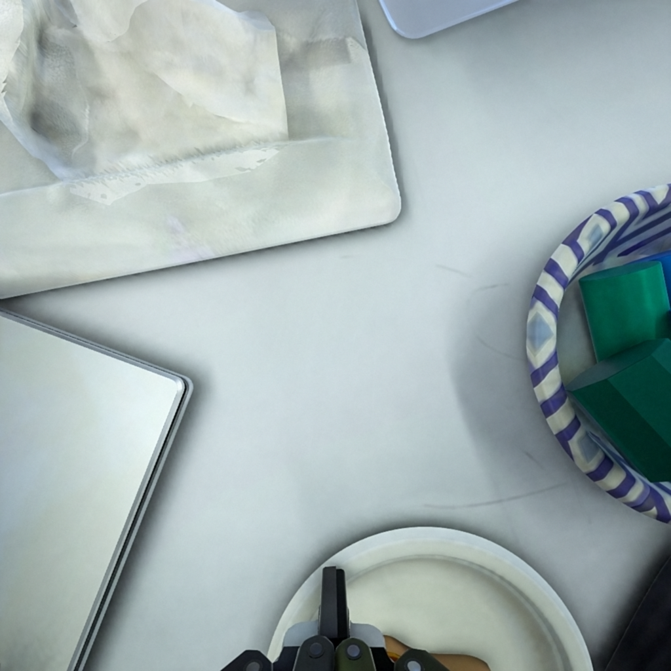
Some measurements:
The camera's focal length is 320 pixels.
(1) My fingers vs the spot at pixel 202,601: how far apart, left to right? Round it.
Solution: Left 7 cm.
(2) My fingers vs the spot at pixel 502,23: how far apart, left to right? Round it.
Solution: Right 10 cm.
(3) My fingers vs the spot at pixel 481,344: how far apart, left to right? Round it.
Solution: Right 8 cm.
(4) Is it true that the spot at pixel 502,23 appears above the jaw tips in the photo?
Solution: Yes.
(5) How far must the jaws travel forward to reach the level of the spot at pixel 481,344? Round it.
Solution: 2 cm.
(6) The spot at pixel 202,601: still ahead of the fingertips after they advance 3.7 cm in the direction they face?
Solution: No.
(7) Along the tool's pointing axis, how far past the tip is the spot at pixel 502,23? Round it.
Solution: 2 cm.
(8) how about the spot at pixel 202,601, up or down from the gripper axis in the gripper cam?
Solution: Down.
